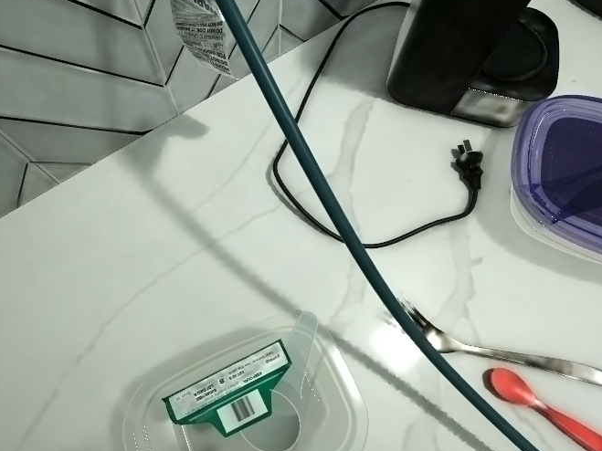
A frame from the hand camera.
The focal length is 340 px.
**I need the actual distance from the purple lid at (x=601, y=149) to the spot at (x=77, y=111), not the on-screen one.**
approx 49.6 cm

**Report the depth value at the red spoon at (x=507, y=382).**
That's 30.3 cm.

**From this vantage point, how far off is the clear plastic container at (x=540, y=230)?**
Estimated at 32.6 cm.

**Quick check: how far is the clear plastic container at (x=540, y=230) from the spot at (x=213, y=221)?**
Approximately 30.5 cm.

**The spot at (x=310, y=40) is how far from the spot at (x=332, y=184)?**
Roughly 21.0 cm.

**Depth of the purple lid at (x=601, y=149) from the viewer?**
35.6 cm from the camera.

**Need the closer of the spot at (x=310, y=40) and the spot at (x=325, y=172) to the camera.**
The spot at (x=325, y=172) sits closer.

